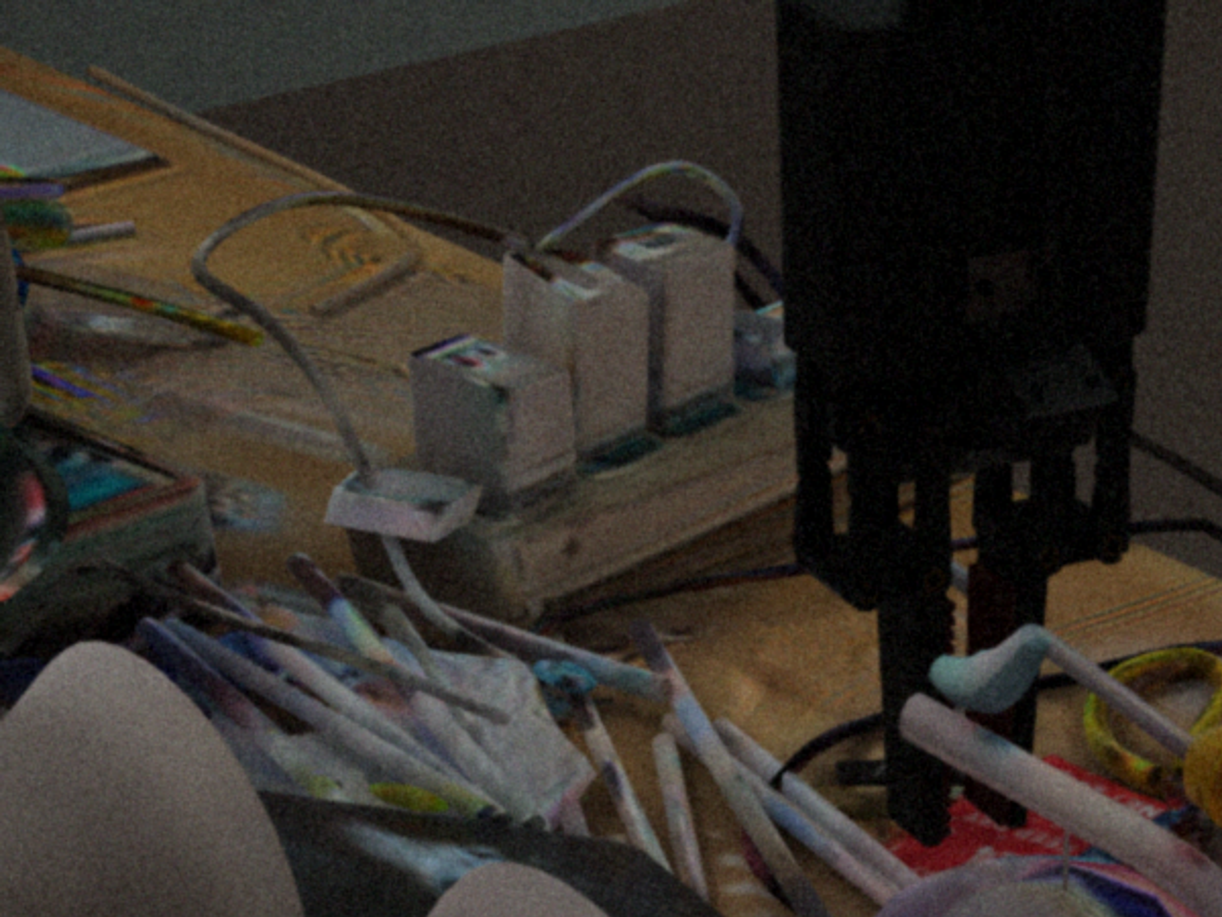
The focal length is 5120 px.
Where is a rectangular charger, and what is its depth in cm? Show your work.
Pixel: (467, 382)
Edges: (486, 340), (500, 511)
Size in the image = √((500 − 486)² + (511 − 340)²) = 172 px
Real size ≈ 5.7 cm
Depth = focal length × real size ÷ size in the image = 5120 × 5.7 ÷ 172 = 169.7 cm
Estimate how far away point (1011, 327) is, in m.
1.304
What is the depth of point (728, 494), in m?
1.665
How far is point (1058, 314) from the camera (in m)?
1.307
